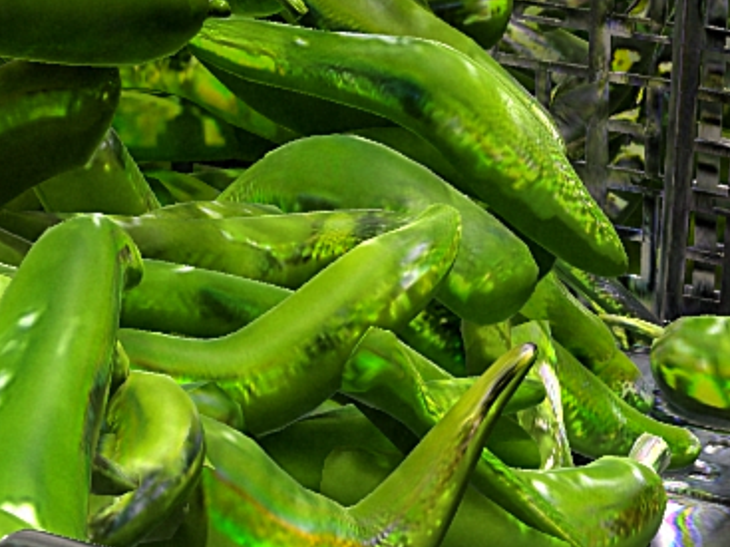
What distance is the point at (x=555, y=136) from the camera at in cm? Just the number.

110

Between the point at (x=573, y=86) and the point at (x=555, y=136), how far is it in cm? Just the number.

11

Give the depth of the point at (x=209, y=211) relative to the camera. Use cm. Just the number.

102

What depth would a depth sensor at the camera report for the point at (x=581, y=450) in cm? Just the number.

111

Give me the range from the camera to the point at (x=526, y=14). Use cm. Just the number.

120

please estimate depth for the point at (x=577, y=355)
Use cm. Just the number.

112

Calculate the distance from the point at (x=581, y=450) to the point at (x=209, y=211). Use cm. Just the number.

17

The point at (x=617, y=305) closer than 200 centimetres to the lens?

yep

